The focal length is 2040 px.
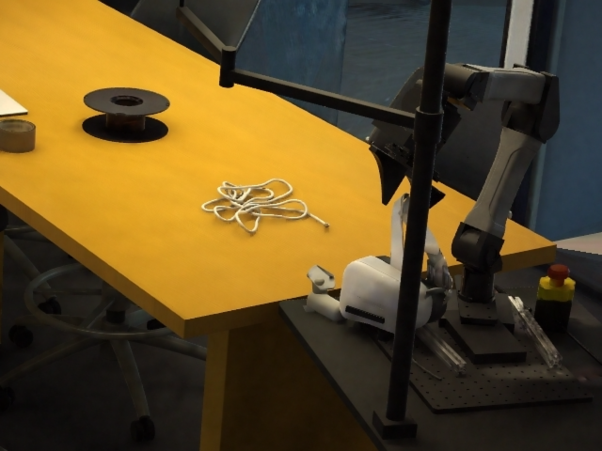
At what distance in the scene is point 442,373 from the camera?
11.860 feet

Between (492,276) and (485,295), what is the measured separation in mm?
38

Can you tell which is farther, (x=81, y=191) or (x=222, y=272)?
(x=81, y=191)

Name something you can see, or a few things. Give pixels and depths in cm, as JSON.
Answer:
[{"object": "handheld controller", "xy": [318, 274], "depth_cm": 384.6}, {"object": "stop button", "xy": [555, 303], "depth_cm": 382.0}, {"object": "stool", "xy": [116, 333], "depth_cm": 539.0}, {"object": "white rope", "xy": [268, 206], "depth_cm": 429.2}, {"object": "black filament spool", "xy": [128, 124], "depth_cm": 468.3}]

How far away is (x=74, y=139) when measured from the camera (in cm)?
463.5

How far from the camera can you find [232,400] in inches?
157.13

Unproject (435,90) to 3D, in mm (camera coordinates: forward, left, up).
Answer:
(3178, -208, 210)

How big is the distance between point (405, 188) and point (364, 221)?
0.789 feet

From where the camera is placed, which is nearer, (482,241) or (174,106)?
(482,241)

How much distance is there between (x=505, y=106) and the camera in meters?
3.79

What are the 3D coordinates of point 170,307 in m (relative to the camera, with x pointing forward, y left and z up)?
(3.814, 0.243, -0.154)

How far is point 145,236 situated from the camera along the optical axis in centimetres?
413.1

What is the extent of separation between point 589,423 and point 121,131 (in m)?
1.59

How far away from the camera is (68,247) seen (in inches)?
161.85

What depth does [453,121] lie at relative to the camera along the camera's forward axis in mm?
3568

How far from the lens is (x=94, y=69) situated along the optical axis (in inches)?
202.14

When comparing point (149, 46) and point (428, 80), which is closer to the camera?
point (428, 80)

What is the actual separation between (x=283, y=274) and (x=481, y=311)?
1.419 ft
